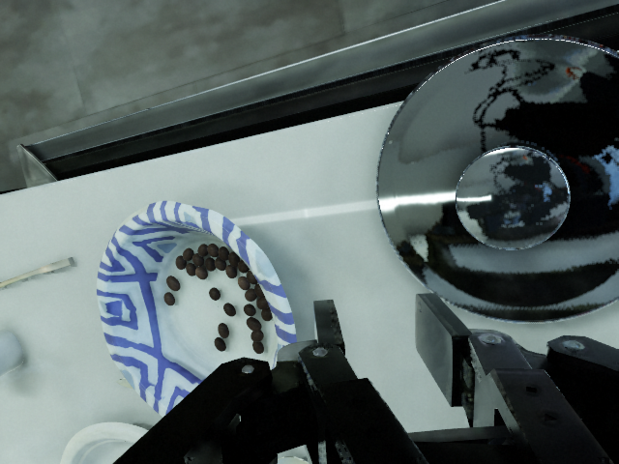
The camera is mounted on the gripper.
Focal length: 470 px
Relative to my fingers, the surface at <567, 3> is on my right.
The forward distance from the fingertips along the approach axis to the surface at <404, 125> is sixty-nine millimetres.
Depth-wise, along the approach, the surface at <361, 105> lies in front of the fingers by one hundred forty-nine millimetres.
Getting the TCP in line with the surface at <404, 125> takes twenty-six millimetres to the right and sixty-nine millimetres up.
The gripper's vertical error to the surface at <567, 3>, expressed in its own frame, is one hundred twenty-nine millimetres up.
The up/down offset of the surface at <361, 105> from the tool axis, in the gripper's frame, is eighty-one millimetres up.
